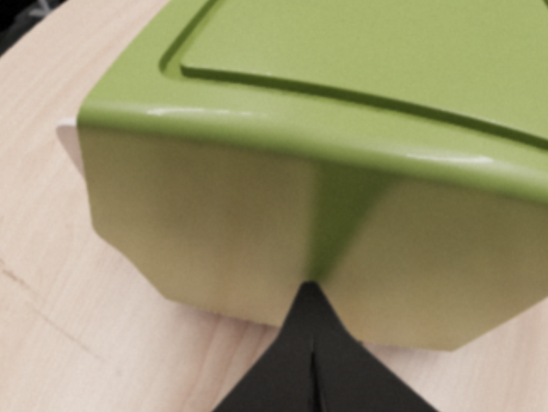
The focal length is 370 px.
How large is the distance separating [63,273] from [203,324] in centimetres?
8.8

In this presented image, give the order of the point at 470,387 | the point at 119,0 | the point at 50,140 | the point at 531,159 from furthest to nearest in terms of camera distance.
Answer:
the point at 119,0 > the point at 50,140 > the point at 470,387 > the point at 531,159

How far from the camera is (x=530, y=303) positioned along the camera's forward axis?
0.294 ft

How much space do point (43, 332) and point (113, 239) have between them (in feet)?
0.333

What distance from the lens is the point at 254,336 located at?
0.548ft

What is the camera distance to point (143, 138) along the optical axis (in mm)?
65

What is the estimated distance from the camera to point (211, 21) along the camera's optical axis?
0.253ft

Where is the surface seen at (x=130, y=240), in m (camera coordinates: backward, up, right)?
(-0.118, -0.012, -0.049)

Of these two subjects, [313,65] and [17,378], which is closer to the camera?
[313,65]

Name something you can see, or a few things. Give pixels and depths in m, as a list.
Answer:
- green box (232, 148): 0.062 m

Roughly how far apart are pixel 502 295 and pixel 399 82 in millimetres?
68

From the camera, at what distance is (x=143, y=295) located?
0.586 feet

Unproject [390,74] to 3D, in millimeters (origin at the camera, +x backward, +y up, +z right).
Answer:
(-65, 25, 22)

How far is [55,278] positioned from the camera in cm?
18.4

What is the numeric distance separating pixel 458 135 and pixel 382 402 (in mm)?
45

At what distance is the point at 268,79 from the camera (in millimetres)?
66

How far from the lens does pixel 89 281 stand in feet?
0.599

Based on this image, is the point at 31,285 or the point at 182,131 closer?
the point at 182,131
